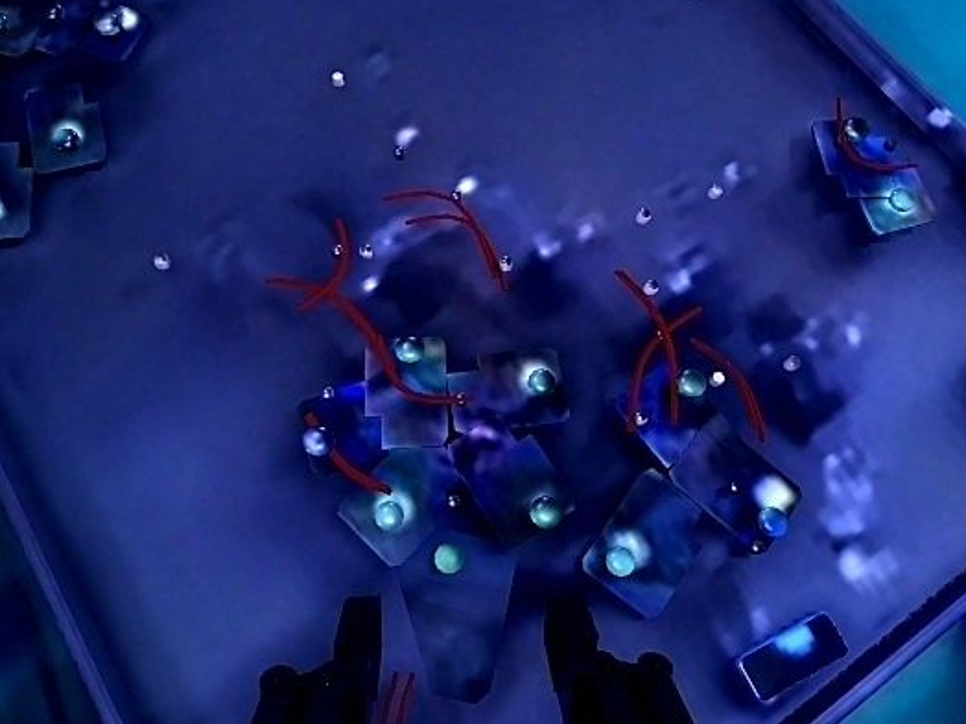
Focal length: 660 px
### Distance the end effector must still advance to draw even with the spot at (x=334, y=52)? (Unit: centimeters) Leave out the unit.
13.4

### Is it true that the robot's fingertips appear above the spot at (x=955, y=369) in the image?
no

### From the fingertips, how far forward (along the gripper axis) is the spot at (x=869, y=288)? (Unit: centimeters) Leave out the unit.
7.4

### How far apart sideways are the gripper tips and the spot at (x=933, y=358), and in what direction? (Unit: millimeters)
152 to the right

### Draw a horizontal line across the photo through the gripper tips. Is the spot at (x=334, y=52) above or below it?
above

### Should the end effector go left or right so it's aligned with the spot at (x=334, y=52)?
left

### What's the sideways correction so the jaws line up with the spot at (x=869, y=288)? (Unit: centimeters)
13.7 to the right

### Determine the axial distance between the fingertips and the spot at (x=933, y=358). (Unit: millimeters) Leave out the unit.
59

